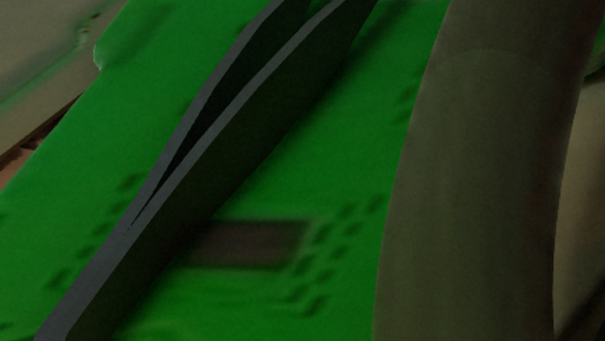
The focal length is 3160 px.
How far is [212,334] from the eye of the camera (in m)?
0.365

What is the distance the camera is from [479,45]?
1.158ft

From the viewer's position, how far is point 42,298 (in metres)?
0.374

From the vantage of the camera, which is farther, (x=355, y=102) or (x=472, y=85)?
(x=355, y=102)

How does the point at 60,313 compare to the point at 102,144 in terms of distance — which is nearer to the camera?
the point at 60,313

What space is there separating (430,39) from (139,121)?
0.146ft

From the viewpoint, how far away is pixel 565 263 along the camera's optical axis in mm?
383

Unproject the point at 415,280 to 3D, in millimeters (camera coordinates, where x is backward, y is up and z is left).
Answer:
(-303, -10, -11)

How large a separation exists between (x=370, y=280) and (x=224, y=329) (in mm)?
20

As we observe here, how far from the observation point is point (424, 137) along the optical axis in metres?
0.336

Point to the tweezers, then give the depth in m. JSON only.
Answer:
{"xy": [175, 198], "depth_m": 0.381}

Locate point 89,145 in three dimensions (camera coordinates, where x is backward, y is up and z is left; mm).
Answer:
(-410, 3, 28)

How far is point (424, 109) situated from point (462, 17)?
2.1 cm

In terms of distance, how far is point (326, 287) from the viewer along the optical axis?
0.373 m

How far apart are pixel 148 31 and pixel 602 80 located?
6.4 cm

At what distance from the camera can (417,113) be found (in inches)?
13.61

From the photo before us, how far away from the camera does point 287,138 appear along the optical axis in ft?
1.341
